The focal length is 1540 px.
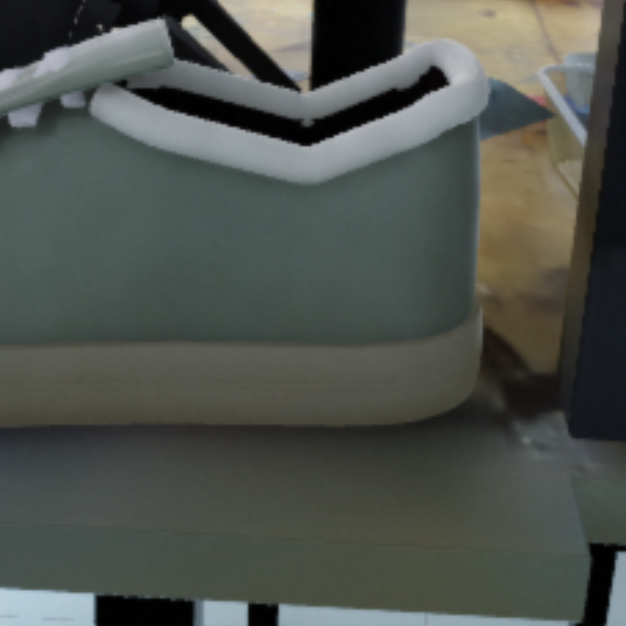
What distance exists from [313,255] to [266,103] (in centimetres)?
6.1

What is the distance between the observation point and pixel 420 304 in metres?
0.456

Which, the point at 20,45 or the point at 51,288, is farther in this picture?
the point at 20,45

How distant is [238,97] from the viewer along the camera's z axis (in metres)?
0.478

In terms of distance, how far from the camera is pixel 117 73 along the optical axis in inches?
16.83

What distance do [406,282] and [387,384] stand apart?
32 mm

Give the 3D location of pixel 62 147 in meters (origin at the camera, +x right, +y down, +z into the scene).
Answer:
(-0.071, -0.047, 0.436)

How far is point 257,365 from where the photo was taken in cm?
45.5

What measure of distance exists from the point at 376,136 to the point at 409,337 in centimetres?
6.3

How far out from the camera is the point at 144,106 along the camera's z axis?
1.408 ft

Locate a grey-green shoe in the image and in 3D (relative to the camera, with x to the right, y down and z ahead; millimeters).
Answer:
(59,235), at (-73, -22, 439)

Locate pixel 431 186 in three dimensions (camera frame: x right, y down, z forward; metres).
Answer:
(0.034, -0.037, 0.443)

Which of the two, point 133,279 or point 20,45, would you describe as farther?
point 20,45

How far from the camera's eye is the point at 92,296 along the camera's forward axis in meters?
0.445

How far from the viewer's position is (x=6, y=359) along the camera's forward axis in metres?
0.446

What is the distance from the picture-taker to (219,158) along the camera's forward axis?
433 mm
